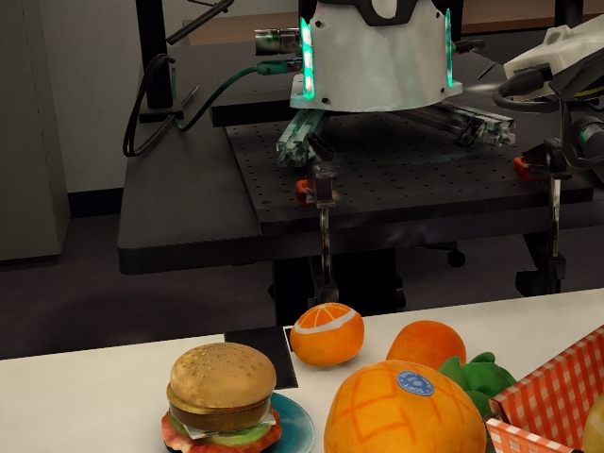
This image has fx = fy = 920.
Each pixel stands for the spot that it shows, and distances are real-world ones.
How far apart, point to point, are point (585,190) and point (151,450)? Close to 45.4 cm.
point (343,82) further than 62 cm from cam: yes
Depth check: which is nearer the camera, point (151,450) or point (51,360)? Point (151,450), I think.
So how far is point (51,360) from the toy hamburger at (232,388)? Somewhere around 24.3 cm.
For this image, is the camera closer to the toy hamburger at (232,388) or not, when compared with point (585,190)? yes
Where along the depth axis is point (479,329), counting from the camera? Point (479,329) sits about 74.8 cm away.
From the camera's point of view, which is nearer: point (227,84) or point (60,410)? point (60,410)
